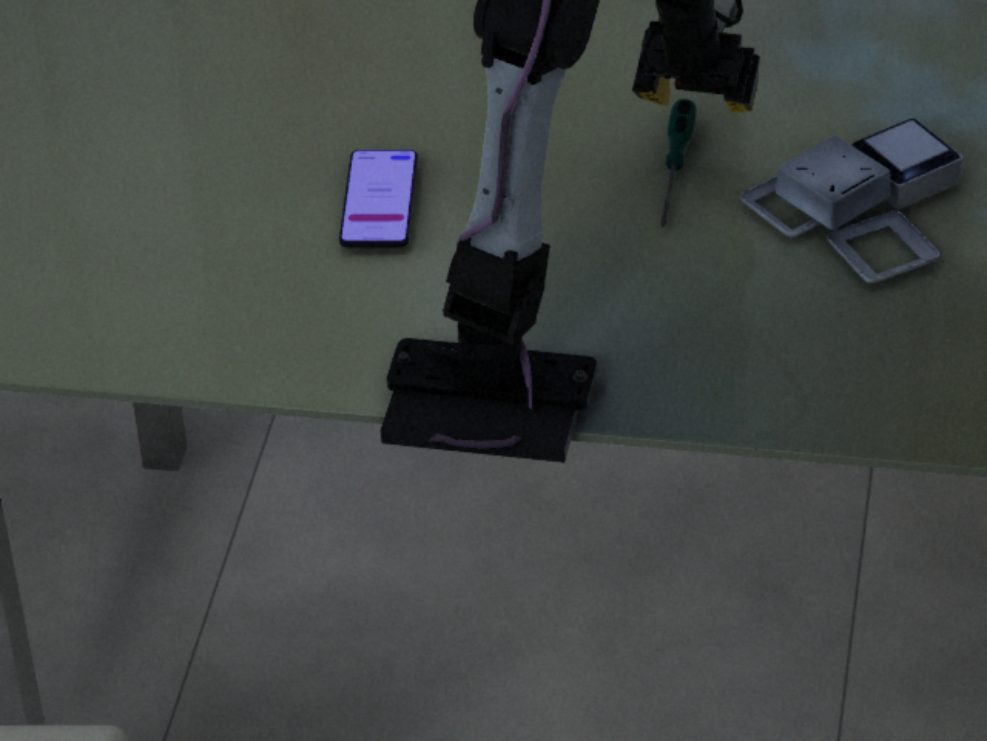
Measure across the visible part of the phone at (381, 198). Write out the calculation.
True span ≈ 7.4 cm
Endpoints: (345, 195), (413, 202)
Apparent span = √((413 - 345)² + (202 - 195)²) = 68 px
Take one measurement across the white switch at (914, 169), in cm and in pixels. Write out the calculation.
True span ≈ 8.7 cm
Endpoints: (895, 125), (927, 197)
Apparent span = √((927 - 895)² + (197 - 125)²) = 79 px
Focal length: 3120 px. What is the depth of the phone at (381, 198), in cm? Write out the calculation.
Depth = focal length × true span / apparent span = 3120 × 7.4 / 68 = 339.5 cm
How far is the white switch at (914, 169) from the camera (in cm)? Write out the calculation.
Depth = focal length × true span / apparent span = 3120 × 8.7 / 79 = 343.6 cm
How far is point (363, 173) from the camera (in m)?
3.31
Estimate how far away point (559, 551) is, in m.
3.97
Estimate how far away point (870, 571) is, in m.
3.92
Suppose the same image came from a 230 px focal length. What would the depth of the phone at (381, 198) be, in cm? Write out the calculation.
Depth = focal length × true span / apparent span = 230 × 7.4 / 68 = 25.0 cm
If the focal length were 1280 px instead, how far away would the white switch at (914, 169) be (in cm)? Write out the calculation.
Depth = focal length × true span / apparent span = 1280 × 8.7 / 79 = 141.0 cm
